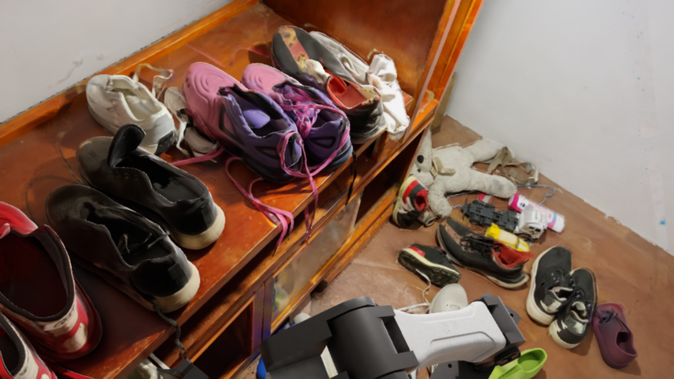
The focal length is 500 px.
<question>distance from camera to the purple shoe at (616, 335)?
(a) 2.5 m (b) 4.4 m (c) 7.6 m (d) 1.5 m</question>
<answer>(d)</answer>
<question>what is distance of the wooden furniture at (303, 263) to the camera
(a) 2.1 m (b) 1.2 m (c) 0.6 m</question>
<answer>(b)</answer>
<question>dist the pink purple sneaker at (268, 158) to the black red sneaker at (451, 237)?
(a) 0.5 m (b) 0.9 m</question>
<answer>(b)</answer>
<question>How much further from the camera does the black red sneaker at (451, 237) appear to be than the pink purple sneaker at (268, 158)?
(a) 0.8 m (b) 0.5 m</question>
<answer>(a)</answer>
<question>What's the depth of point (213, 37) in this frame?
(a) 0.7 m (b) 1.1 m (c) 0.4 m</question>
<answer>(b)</answer>
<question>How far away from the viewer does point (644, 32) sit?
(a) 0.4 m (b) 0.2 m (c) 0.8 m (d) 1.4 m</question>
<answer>(d)</answer>
